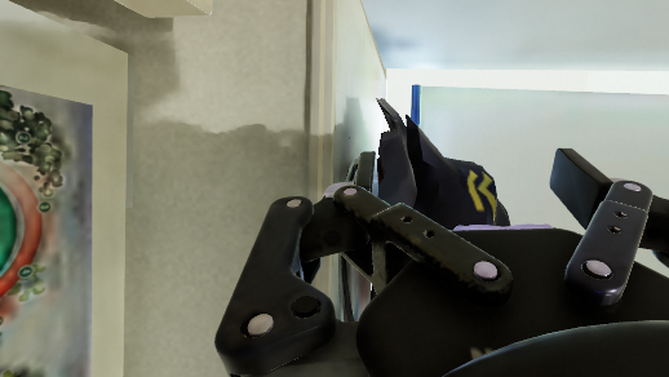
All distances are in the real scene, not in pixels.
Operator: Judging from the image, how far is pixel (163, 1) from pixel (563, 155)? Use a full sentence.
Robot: The distance of pixel (163, 1) from pixel (563, 155) is about 21.1 centimeters.
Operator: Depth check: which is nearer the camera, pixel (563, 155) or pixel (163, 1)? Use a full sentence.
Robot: Comparing pixel (563, 155) with pixel (163, 1), the nearer to the camera is pixel (563, 155).
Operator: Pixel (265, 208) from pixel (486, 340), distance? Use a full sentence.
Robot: The vector from pixel (265, 208) to pixel (486, 340) has a length of 22.5 centimeters.
